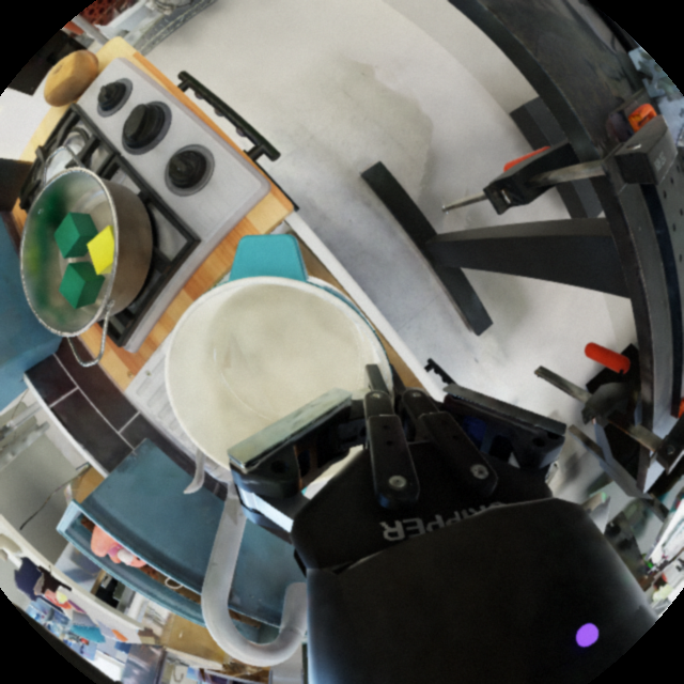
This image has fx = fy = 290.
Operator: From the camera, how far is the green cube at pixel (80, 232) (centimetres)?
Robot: Estimated at 15.9 cm.
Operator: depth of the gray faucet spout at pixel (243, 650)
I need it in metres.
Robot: The depth is 0.107 m.
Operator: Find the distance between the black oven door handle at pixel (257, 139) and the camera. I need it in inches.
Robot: 10.1 in or so.
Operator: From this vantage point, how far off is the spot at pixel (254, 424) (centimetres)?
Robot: 20.3 cm.
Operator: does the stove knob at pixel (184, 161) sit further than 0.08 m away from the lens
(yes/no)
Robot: Yes
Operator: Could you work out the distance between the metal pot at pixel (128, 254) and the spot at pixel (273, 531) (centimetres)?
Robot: Just about 35.3 cm.
